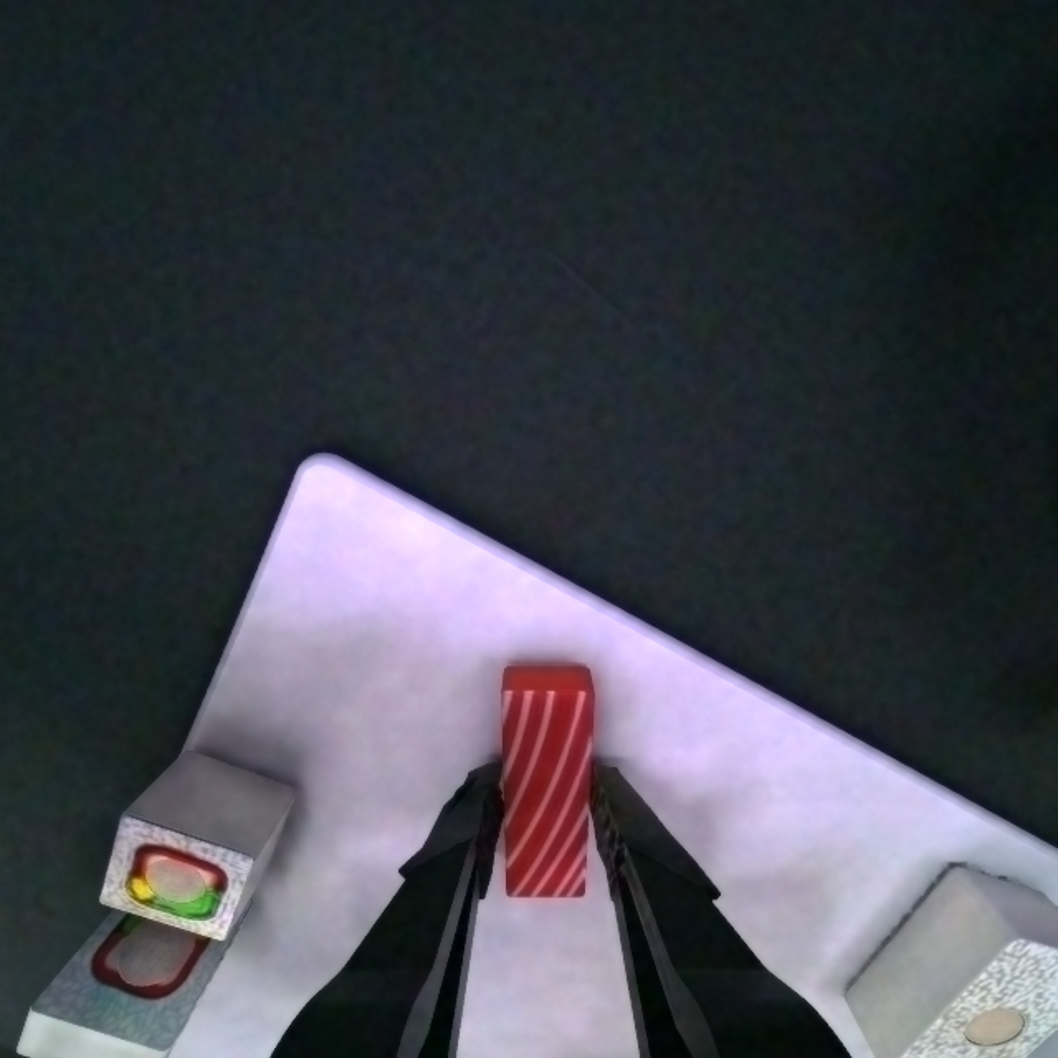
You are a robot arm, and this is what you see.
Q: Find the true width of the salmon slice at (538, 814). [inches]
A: roughly 1.0 inches
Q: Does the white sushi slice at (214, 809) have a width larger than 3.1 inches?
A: no
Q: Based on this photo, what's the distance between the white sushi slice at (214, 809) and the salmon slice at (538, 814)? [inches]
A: roughly 3.6 inches
